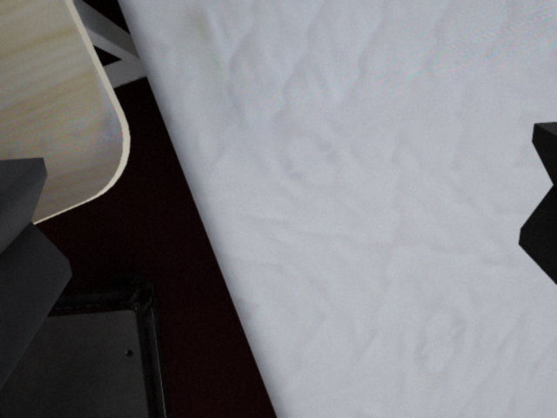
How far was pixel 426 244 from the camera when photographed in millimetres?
501

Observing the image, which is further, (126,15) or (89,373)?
(89,373)

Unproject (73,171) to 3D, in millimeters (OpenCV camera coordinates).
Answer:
(-142, -26, 376)

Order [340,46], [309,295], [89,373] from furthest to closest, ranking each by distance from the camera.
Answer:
[89,373], [309,295], [340,46]

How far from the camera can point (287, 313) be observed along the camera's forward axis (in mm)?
507

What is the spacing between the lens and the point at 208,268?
1.089 meters

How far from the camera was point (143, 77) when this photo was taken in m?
1.034

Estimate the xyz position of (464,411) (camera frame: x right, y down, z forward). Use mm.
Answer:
(180, 196, 524)

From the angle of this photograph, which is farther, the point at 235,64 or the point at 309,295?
the point at 309,295

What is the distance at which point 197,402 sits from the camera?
1.128m

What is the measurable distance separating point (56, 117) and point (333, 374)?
0.334 metres

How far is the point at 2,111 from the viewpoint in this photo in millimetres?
370

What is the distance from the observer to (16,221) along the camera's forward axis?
0.079 meters

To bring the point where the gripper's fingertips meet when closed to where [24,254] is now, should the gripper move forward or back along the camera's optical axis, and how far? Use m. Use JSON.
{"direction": "back", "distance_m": 0.019}

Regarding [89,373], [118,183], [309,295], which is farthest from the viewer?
[118,183]

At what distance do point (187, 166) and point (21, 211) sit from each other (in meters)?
0.420

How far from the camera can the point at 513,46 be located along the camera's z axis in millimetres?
477

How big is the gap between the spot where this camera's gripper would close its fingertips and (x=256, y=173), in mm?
388

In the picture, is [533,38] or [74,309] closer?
[533,38]

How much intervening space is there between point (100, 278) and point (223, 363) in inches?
11.95

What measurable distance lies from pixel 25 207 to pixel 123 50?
73.6 cm

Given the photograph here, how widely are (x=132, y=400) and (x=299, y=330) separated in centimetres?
35.2

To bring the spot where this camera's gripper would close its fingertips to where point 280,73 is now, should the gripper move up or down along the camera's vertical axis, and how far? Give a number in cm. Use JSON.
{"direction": "up", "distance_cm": 11.2}

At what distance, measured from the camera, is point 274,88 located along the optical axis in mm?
478

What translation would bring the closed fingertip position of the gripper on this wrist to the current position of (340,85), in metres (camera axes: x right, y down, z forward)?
(0.053, -0.102, 0.377)

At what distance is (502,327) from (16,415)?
63.8 cm

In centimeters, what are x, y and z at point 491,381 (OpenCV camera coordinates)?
(20.4, 16.6, 52.1)
